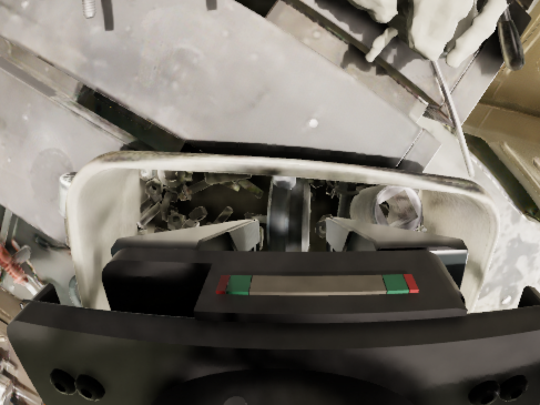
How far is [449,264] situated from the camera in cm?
7.1

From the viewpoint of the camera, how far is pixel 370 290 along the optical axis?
0.06 m

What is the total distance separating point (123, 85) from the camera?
0.17 m

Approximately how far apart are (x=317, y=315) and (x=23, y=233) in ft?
2.19

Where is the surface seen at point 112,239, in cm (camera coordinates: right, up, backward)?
(-7.3, -1.7, -16.3)

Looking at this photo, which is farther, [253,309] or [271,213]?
[271,213]

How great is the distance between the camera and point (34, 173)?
7.38 inches

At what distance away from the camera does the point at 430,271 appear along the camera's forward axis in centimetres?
6.2

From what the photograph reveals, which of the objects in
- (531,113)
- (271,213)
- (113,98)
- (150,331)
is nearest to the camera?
(150,331)

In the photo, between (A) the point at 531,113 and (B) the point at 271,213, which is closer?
(B) the point at 271,213

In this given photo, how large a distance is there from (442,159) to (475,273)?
1.410 feet

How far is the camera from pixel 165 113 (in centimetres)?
18.0

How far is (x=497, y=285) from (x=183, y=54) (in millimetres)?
711

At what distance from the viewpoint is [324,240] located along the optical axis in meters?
0.20

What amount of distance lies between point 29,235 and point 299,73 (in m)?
0.59

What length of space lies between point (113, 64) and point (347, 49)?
123 mm

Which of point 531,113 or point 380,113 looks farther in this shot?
point 531,113

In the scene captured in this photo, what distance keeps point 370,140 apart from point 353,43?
5.3cm

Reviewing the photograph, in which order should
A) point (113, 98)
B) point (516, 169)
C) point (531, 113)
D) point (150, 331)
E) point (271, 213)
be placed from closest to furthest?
point (150, 331)
point (271, 213)
point (113, 98)
point (531, 113)
point (516, 169)

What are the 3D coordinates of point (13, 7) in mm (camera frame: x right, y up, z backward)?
(-144, 106, -153)

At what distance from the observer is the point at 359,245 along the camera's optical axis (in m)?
0.09

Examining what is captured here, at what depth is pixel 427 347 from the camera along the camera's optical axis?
47 millimetres

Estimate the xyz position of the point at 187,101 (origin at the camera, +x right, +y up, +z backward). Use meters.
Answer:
(-0.041, 0.050, -0.178)
